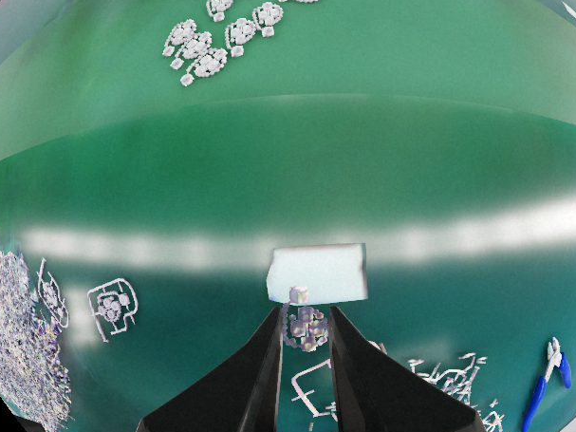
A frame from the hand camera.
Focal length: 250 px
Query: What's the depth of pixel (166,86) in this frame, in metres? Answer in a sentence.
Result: Pixel (166,86) sits 0.139 metres from the camera.
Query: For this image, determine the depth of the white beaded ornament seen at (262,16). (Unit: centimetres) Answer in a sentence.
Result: The distance from the camera to the white beaded ornament seen at (262,16) is 13.3 centimetres.
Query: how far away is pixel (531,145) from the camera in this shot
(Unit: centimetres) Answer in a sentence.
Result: The z-distance from the camera to pixel (531,145) is 12.2 centimetres.
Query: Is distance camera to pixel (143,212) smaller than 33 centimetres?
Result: Yes
